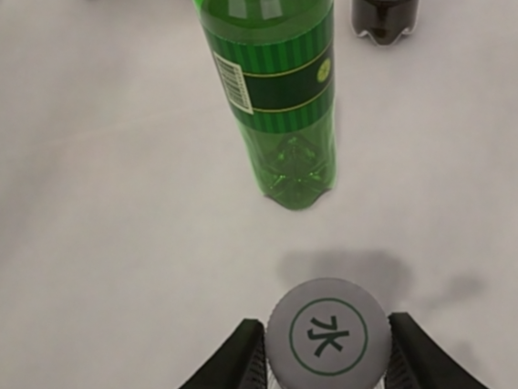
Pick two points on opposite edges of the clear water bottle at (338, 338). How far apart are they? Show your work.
Actual span ≈ 3.0 cm
Opposite edges: (271, 372), (385, 315)
Span in the image = √((385 − 271)² + (372 − 315)²) = 127 px
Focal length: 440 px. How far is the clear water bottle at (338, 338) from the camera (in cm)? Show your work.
Depth = focal length × actual span ÷ span in the image = 440 × 3.0 ÷ 127 = 10.4 cm
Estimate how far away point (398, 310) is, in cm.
28.9
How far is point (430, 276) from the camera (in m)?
0.298
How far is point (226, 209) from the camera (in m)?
0.328
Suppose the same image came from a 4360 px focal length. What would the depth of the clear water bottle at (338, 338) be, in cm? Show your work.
Depth = focal length × actual span ÷ span in the image = 4360 × 3.0 ÷ 127 = 103.0 cm
